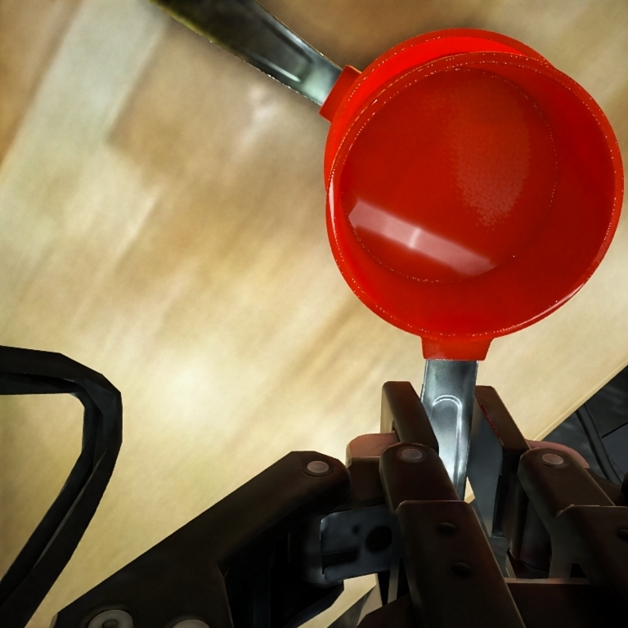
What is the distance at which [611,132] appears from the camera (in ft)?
0.413

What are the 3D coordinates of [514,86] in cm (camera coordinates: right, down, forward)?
(4.8, -5.5, 15.1)

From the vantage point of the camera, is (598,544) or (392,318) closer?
(598,544)

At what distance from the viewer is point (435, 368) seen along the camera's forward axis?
0.149 m

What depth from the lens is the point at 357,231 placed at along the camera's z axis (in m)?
0.165

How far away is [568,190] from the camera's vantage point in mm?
153

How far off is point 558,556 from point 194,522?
0.058m

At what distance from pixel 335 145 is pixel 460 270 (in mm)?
53

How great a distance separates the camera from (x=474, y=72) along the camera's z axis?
15.0 cm

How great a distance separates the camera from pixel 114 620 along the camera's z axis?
7.7 cm

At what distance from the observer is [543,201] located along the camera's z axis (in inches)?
6.36

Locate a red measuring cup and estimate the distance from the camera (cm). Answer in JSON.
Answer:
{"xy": [470, 199], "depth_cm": 16.2}

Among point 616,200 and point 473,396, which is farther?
point 473,396

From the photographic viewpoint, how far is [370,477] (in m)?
0.122

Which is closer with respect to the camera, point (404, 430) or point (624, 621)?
point (624, 621)

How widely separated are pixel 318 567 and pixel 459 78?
0.114m

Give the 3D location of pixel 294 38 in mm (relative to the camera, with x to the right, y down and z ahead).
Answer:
(-5, -78, 179)

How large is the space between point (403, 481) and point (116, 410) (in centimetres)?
6.2
